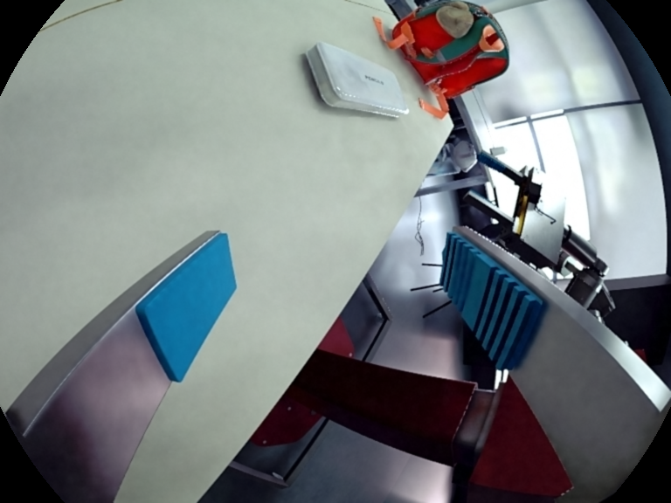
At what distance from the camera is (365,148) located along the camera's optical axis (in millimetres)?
317

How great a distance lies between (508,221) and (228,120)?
370 mm

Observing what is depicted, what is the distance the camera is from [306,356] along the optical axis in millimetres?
224

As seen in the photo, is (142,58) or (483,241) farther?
(142,58)

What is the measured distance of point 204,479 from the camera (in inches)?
5.17

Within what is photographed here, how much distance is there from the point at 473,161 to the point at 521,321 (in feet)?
6.489

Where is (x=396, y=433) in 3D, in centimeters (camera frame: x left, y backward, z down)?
(-11.2, -37.7, 33.6)

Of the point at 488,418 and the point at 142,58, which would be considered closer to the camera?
the point at 142,58

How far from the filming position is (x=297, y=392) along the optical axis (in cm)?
60.1

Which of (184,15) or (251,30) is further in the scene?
(251,30)

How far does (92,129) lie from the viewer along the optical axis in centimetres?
10.3

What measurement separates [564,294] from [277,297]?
0.200 metres

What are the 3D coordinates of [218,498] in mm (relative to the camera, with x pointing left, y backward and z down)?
(540, -689, 1142)

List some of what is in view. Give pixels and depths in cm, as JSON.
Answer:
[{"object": "white box", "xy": [356, 88], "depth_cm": 26.5}]

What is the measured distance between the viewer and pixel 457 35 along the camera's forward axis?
336mm

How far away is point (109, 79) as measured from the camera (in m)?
0.105

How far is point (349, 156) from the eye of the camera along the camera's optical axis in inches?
11.45

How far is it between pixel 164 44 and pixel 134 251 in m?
0.182
